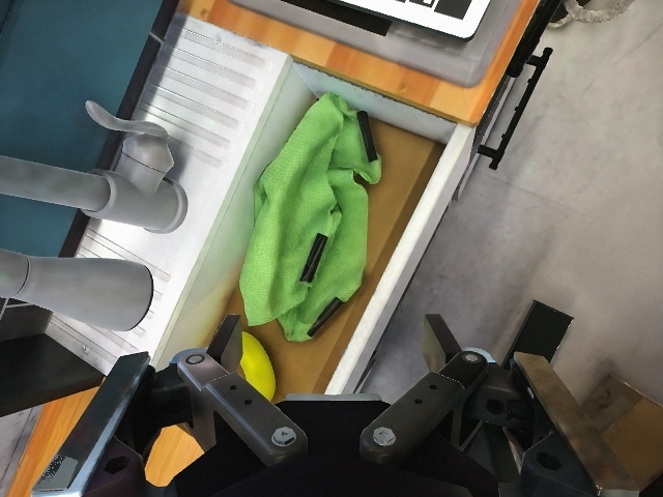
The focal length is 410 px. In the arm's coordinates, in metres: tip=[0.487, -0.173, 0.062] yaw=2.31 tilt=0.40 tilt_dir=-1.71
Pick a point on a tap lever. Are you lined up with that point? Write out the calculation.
Tap lever: at (139, 146)
Spot straight below the gripper: (372, 299)
Offset right in the picture ≈ -0.159 m
Offset up in the picture ≈ 0.115 m
Picture right, in the arm's axes = (cos(yaw), sin(yaw)) = (cos(2.31), sin(2.31)) = (-0.674, 0.739)
Picture up, in the arm's axes = (-sin(yaw), cos(yaw)) = (-0.739, -0.674)
Move = offset right × picture right + offset up × picture up = -0.159 × (-0.674, 0.739) + 0.115 × (-0.739, -0.674) = (0.022, -0.195) m
Goal = tip + move = (0.487, -0.173) + (0.022, -0.195) = (0.509, -0.368) m
Length of the move = √(0.022² + (-0.195)²) = 0.196 m
Lined up (within 0.02 m)? 0.196 ≥ 0.02, so no
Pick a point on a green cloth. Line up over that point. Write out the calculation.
Green cloth: at (310, 188)
Spot straight below the gripper: (372, 299)
Offset right in the picture ≈ -0.071 m
Offset up in the picture ≈ 0.102 m
Picture right, in the arm's axes = (cos(yaw), sin(yaw)) = (cos(2.31), sin(2.31)) = (-0.674, 0.739)
Picture up, in the arm's axes = (-sin(yaw), cos(yaw)) = (-0.739, -0.674)
Move = offset right × picture right + offset up × picture up = -0.071 × (-0.674, 0.739) + 0.102 × (-0.739, -0.674) = (-0.028, -0.121) m
Goal = tip + move = (0.487, -0.173) + (-0.028, -0.121) = (0.459, -0.294) m
Length of the move = √((-0.028)² + (-0.121)²) = 0.124 m
Lined up before moving (within 0.02 m)? 0.124 ≥ 0.02, so no
